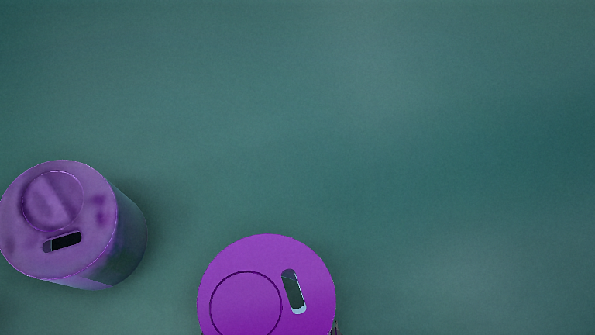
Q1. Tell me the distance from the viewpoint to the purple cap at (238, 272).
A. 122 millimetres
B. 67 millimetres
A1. A. 122 millimetres

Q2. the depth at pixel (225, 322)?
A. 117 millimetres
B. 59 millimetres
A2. A. 117 millimetres

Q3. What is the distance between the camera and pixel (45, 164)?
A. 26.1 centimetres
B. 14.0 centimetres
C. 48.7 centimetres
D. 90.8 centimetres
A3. B. 14.0 centimetres

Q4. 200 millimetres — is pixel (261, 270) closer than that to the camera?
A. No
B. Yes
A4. B. Yes

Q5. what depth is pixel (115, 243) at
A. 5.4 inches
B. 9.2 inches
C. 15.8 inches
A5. A. 5.4 inches

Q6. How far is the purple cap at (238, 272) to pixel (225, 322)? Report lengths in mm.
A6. 10 millimetres.

